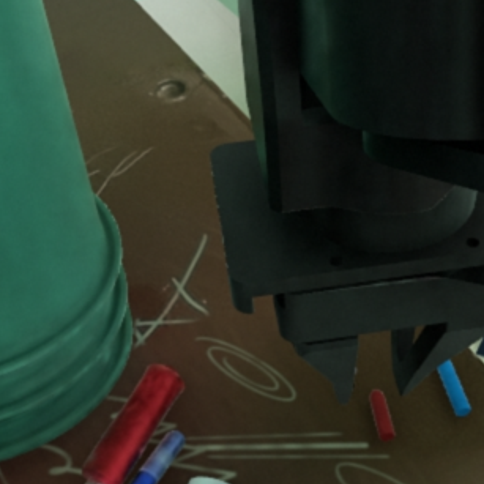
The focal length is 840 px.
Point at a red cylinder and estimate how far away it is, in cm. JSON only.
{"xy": [158, 380], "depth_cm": 35.8}
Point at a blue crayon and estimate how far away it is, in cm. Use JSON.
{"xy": [446, 376], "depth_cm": 36.5}
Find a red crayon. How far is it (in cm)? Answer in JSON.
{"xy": [383, 432], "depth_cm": 34.8}
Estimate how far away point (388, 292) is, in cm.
25.0
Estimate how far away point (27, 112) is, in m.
0.278
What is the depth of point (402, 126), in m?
0.143
